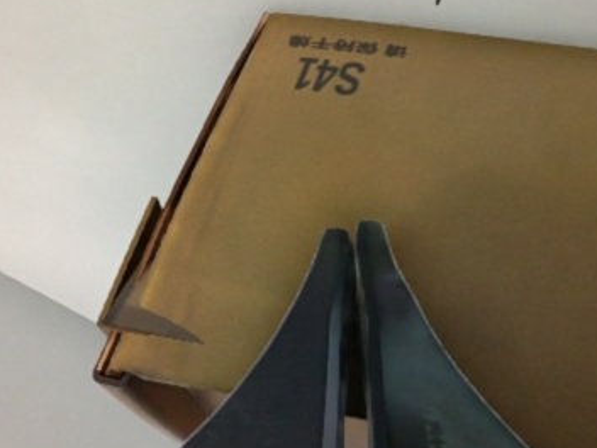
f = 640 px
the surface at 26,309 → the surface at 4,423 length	0.09 m
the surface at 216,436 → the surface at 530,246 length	0.10 m
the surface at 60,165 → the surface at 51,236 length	0.11 m
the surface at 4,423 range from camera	0.55 m
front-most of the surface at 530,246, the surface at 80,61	the surface at 530,246
